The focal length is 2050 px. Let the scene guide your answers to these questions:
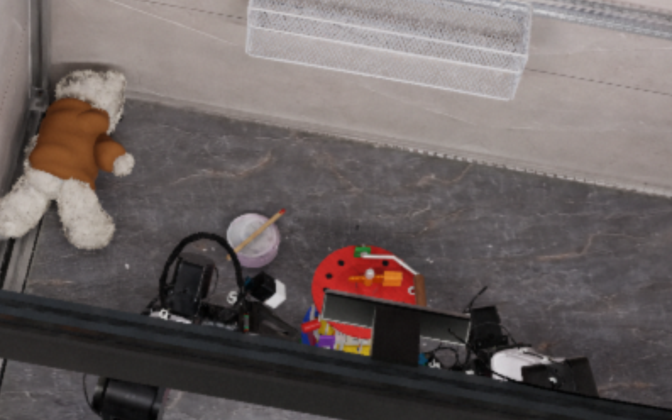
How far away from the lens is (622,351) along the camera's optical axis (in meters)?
3.35

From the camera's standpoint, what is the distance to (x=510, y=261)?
3.42 meters

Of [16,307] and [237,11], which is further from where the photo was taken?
[237,11]

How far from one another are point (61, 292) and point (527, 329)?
2.480 feet

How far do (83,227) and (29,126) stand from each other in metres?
0.31

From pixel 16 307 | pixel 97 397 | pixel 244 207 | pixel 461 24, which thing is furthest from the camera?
pixel 244 207

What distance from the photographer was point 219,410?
3199mm

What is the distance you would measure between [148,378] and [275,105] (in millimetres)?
1382

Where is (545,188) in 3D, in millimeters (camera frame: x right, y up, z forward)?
(357, 36, 3509)

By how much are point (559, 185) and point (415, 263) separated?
12.11 inches

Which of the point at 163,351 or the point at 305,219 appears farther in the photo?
the point at 305,219

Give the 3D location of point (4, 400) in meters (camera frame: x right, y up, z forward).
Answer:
(-0.514, -0.295, 3.167)

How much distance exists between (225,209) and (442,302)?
39.1 cm

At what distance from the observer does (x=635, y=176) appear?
3.55 m

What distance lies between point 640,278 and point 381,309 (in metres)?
1.27

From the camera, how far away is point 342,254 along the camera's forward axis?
3157 mm

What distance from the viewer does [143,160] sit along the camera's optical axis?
3.45 meters

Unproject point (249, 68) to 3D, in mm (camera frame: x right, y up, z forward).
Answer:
(-145, 238, 3453)

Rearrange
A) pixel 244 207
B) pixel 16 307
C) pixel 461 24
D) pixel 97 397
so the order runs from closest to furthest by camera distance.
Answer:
1. pixel 16 307
2. pixel 97 397
3. pixel 461 24
4. pixel 244 207

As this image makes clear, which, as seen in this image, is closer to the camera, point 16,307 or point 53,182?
point 16,307

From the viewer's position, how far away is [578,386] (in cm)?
279.8

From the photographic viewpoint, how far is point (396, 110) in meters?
3.49

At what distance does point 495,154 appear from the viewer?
11.649 feet
